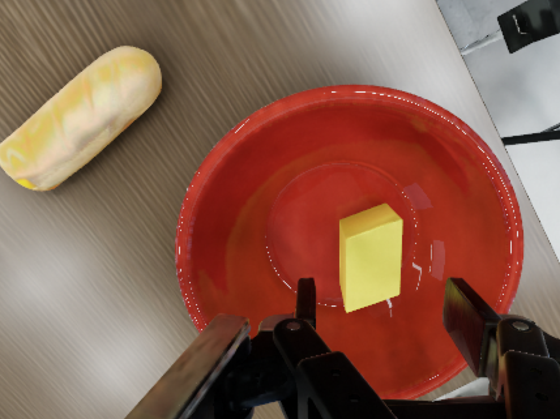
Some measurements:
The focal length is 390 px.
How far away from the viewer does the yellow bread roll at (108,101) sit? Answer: ~19.8 cm
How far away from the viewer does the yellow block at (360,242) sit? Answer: ~18.3 cm
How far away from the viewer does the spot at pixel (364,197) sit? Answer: ~21.6 cm
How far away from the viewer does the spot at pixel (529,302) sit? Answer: ~22.6 cm
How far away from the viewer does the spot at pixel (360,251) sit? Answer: ~18.4 cm
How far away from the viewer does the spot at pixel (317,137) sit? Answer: ~19.5 cm
